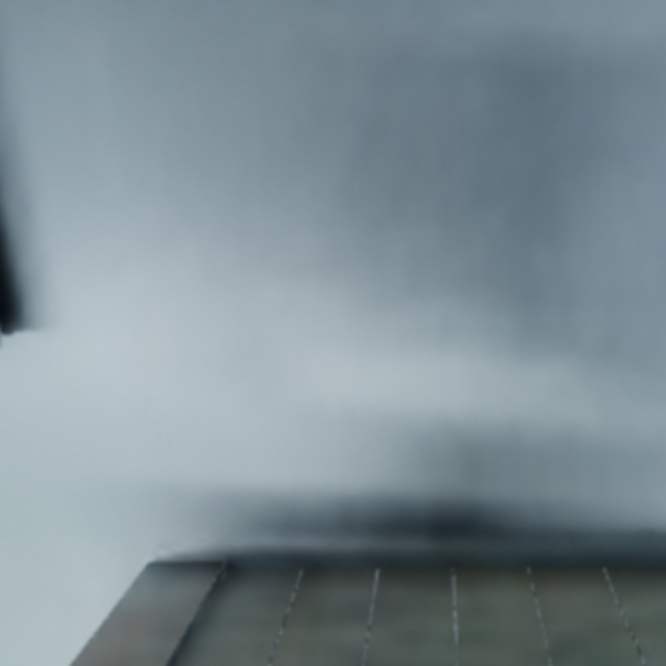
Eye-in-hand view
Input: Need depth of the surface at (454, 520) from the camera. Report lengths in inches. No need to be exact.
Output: Looks like 7 inches.
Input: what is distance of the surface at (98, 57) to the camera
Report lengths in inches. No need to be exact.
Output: Looks like 7 inches.
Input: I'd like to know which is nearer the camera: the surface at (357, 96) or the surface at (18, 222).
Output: The surface at (357, 96) is closest.
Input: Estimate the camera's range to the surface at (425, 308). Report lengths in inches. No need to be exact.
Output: Maybe 7 inches.
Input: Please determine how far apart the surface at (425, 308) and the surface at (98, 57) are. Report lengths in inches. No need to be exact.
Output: The distance is about 4 inches.
